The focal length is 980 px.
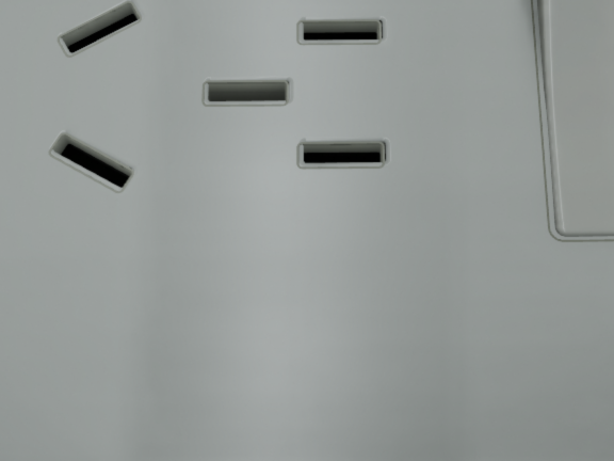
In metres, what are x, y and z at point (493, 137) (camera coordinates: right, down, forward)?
(0.018, -0.009, 0.093)

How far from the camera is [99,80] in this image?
0.096 metres

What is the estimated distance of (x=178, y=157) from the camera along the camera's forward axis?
9.3 cm

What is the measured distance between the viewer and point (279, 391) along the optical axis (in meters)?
0.087

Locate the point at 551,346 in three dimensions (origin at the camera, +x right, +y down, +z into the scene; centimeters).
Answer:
(2.2, 1.0, 8.7)

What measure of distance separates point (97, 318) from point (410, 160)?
32 millimetres

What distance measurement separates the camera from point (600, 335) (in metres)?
0.088

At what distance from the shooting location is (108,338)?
8.9 cm

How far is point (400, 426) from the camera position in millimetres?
86

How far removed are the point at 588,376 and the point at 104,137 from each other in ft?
0.163

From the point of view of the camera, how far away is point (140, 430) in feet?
0.283

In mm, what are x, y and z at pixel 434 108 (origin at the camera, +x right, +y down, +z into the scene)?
(12, -12, 94)

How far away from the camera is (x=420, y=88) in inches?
3.73

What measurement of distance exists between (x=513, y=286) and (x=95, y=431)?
3.9 cm

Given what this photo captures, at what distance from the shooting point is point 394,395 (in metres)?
0.087

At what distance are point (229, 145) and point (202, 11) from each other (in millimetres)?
15
